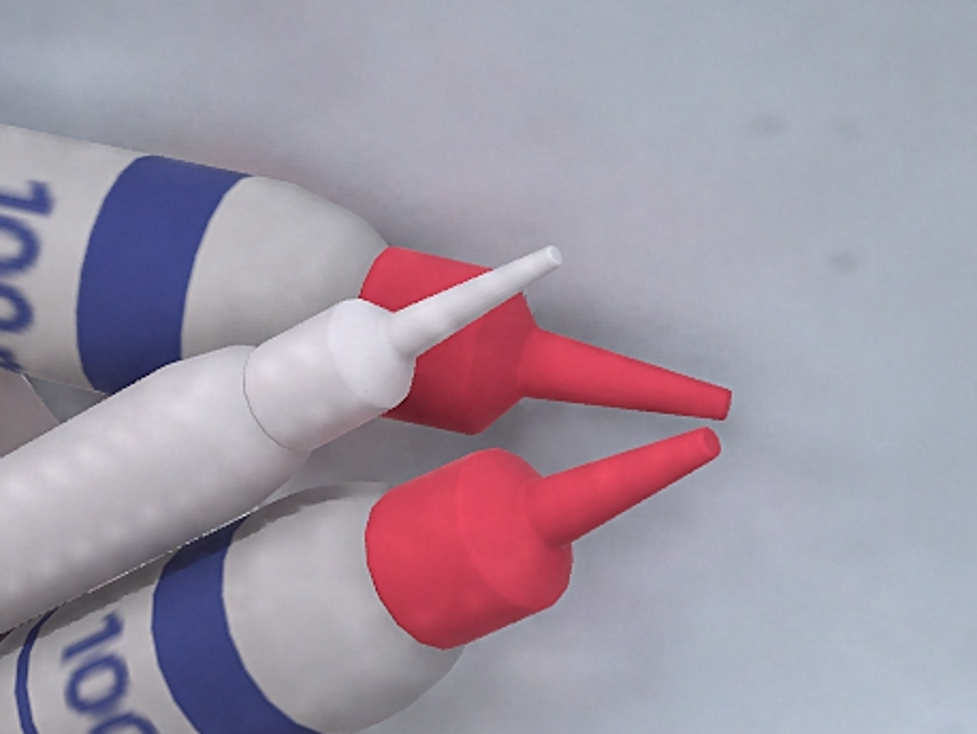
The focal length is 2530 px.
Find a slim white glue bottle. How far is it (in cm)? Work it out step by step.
Location: (131, 493)
Opposite edges: (50, 431), (121, 573)
Size in the image = sqrt((121 - 50)^2 + (573 - 431)^2) = 159 px
True size ≈ 2.4 cm
Depth = focal length * true size / size in the image = 2530 * 2.4 / 159 = 38.2 cm
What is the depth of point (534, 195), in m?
0.393
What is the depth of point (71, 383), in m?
0.403
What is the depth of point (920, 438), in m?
0.391
